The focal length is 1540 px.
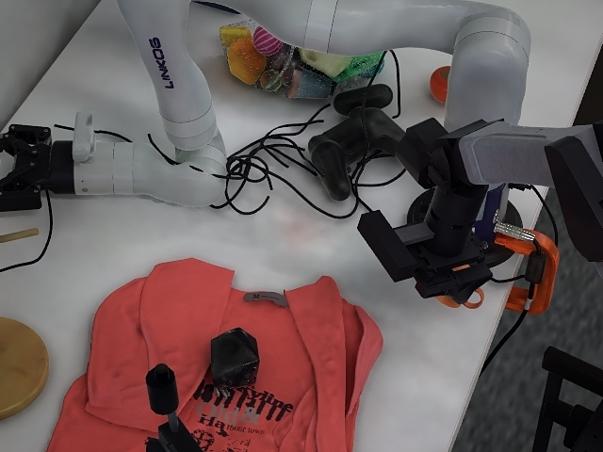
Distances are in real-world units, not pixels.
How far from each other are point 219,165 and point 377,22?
0.348 meters

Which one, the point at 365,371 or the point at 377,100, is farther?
the point at 377,100

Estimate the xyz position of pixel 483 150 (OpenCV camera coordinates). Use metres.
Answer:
(0.197, -0.082, 1.661)

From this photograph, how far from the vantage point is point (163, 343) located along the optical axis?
191.8 centimetres

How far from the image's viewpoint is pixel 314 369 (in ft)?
6.222

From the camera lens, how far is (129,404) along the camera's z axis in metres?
1.860

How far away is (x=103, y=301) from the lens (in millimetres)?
1965

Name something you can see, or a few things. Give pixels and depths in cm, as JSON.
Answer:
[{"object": "black faceted block", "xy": [229, 367], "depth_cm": 186.2}]

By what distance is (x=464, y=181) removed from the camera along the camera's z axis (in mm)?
1709

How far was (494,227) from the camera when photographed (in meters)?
2.038

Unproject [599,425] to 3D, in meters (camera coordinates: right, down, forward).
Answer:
(0.338, 0.226, 1.741)

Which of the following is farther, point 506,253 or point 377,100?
point 377,100

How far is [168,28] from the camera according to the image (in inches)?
74.17

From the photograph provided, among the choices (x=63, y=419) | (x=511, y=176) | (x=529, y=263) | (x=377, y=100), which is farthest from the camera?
(x=377, y=100)

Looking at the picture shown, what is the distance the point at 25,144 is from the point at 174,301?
335 millimetres

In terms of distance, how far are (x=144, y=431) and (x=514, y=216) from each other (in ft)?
1.969

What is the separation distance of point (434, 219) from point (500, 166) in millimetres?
176

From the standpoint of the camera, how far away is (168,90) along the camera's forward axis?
1971mm
